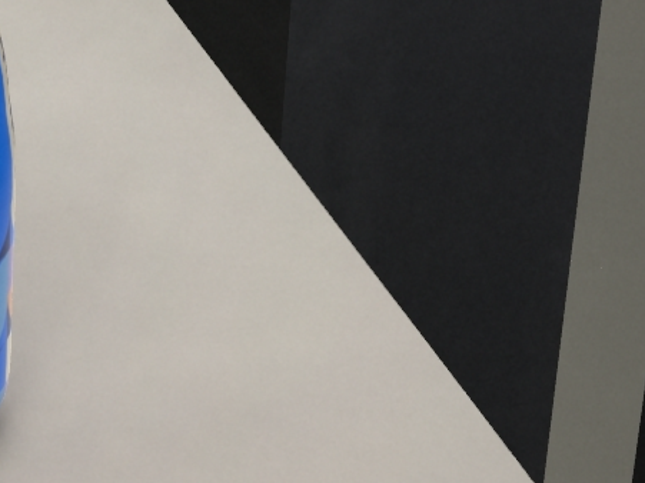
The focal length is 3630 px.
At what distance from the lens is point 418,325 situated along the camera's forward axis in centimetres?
156.2

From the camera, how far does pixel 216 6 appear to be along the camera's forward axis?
5.051 ft

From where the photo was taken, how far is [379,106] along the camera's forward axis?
1.497 meters

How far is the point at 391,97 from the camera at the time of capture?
1.497 m

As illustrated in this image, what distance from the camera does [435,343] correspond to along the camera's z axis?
1.571m
